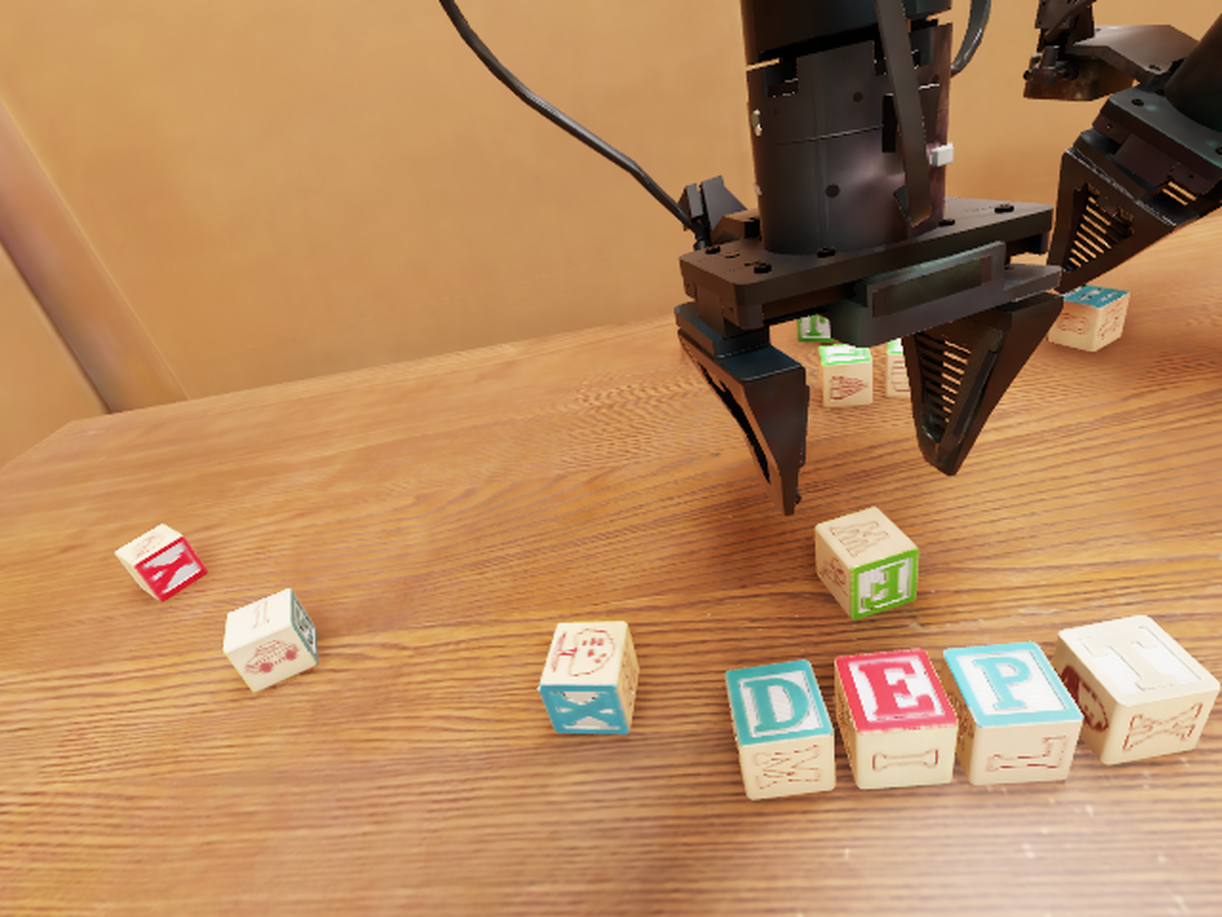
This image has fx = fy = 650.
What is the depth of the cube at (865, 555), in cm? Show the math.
Physical size ~ 4.2 cm
Edges: (853, 513), (883, 611)
Size in the image = sqrt((883 - 853)**2 + (611 - 513)**2) = 102 px
Depth = focal length * physical size / size in the image = 650 * 4.2 / 102 = 26.8 cm
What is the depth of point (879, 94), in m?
0.17
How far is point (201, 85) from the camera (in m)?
0.57
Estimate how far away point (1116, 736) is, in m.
0.20
